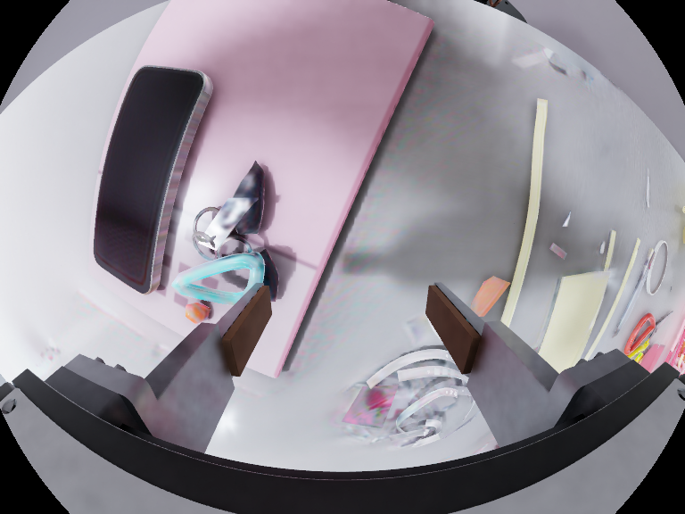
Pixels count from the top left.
[request] Compute the norm of the vector from the yellow paper sheet at column 589, row 286 to the long yellow paper strip at column 530, row 224. (Unit: cm) Digits only.
[reply] 12
[request] Compute the norm of the vector from the point at column 283, row 140 to the orange paper scrap at column 482, row 303. (Unit: cm) Digits only.
[reply] 18
[request] Compute the norm of the vector from the curled strip at column 429, row 396 to the smartphone at column 138, row 199. (Unit: cm) Digits only.
[reply] 26
[request] Compute the norm of the vector from the point at column 356, row 413 to the point at column 325, row 146. (Unit: cm) Digits only.
[reply] 22
[request] Compute the norm of the vector from the point at column 460, row 347 to the point at column 100, row 202. (Unit: cm) Digits only.
[reply] 24
[request] Compute the norm of the vector from the point at column 225, row 115 to the point at column 220, row 178. (Unit: cm) Digits only.
[reply] 4
